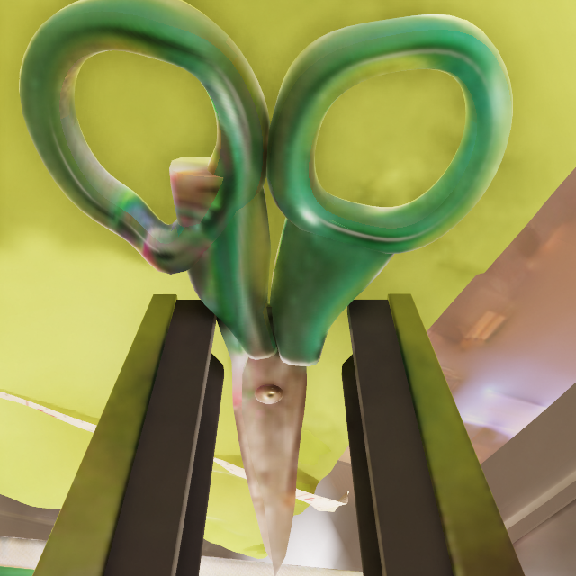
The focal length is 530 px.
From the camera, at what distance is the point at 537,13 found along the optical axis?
0.099 m

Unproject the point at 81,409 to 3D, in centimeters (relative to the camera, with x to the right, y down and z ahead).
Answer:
(-6.3, 3.7, 16.2)

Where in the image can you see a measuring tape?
(59, 416)

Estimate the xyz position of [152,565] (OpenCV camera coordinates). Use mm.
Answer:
(-15, 32, 61)

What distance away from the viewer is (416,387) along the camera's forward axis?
8.1 cm

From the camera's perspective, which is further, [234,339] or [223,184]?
[234,339]

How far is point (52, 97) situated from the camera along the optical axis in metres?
0.071

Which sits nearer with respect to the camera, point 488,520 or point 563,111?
point 488,520

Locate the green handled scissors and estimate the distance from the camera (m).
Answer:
[274, 333], 0.099 m

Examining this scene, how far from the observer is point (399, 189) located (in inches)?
4.69

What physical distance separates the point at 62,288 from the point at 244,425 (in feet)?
0.192

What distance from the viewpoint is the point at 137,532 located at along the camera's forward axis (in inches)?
2.52

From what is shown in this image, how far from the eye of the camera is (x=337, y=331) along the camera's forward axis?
14.5cm

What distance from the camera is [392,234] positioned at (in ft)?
0.274

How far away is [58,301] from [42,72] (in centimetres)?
8.0

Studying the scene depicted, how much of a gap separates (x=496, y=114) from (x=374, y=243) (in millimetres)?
25

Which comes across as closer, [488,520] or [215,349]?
[488,520]

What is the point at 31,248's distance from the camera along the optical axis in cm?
12.8

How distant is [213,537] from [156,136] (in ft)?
0.537
